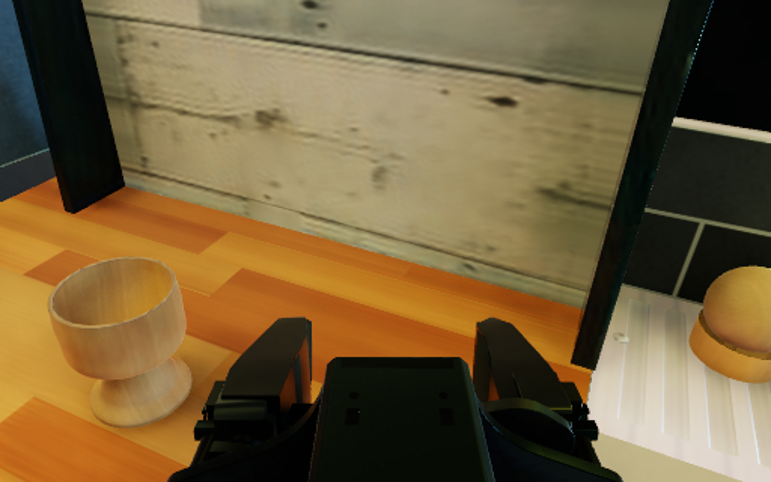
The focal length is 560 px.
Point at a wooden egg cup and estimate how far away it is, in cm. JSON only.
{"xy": [127, 342], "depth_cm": 20.5}
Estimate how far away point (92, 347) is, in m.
0.20
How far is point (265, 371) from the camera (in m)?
0.14
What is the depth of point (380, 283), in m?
0.32
